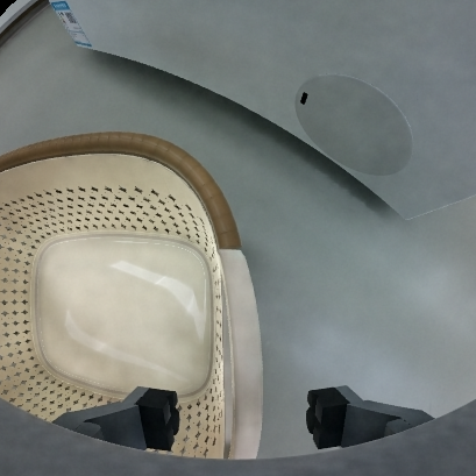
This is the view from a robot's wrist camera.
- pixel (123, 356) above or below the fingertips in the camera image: above
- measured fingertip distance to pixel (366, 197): 266 millimeters
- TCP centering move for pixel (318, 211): right by 84 millimeters, up by 125 millimeters
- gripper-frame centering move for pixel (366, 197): right by 148 millimeters, up by 147 millimeters
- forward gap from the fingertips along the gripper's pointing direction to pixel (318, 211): 164 millimeters
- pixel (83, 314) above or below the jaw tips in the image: above
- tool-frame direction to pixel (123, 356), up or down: down
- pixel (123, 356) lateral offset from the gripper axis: left by 127 millimeters
